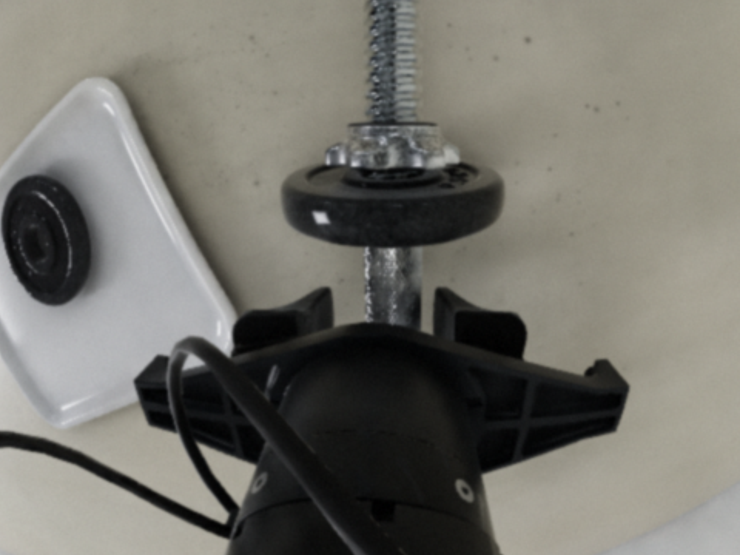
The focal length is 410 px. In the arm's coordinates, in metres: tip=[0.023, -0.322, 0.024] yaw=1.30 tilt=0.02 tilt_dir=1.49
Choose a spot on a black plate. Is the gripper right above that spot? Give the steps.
Black plate: at (17, 232)
Where the gripper would land: (384, 288)
Error right in the image: about -0.259 m
Error up in the image: about 0.041 m
Image right, in the arm's axes = (cos(yaw), sin(yaw)) = (cos(1.30), sin(1.30)) = (0.267, 0.964)
Image up, in the arm's axes = (-sin(yaw), cos(yaw)) = (-0.964, 0.267)
Move = error right * image right + error up * image up = -0.259 * (0.267, 0.964) + 0.041 * (-0.964, 0.267) = (-0.109, -0.239) m
New position = tip + move = (0.023, -0.322) + (-0.109, -0.239) = (-0.086, -0.561) m
Length of the move = sqrt((-0.109)^2 + (-0.239)^2) = 0.263 m
Lined up (within 0.02 m)? 0.263 >= 0.02, so no
